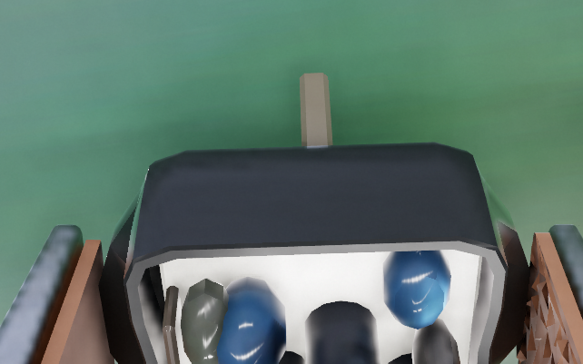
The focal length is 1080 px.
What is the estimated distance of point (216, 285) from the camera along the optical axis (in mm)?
123

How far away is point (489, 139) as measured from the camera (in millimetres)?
189

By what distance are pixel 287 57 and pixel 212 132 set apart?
1.9cm

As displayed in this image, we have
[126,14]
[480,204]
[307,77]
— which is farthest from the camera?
[126,14]

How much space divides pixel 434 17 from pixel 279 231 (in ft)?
0.24

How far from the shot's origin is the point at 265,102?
0.610ft

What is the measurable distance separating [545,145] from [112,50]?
0.252 feet

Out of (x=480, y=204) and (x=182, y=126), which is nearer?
(x=480, y=204)

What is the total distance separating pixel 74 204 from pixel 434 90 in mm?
66

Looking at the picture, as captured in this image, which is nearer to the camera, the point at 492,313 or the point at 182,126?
the point at 492,313

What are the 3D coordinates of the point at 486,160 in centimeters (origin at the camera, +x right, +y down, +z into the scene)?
(3.4, -0.4, 19.0)

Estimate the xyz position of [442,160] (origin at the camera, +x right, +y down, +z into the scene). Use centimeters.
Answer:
(1.8, -0.3, 13.0)

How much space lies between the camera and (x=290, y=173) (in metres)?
0.13

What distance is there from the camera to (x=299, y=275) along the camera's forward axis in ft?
0.42

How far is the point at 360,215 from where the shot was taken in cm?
12.3

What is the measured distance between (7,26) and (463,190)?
91mm

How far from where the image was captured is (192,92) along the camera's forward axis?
185mm

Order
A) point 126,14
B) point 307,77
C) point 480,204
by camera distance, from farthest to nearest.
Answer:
point 126,14 → point 307,77 → point 480,204

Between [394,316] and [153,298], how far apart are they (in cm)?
3.0

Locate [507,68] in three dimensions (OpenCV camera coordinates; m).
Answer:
(0.037, -0.019, 0.185)

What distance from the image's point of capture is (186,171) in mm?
130

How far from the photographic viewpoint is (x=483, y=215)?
0.12m

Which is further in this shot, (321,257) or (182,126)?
(182,126)
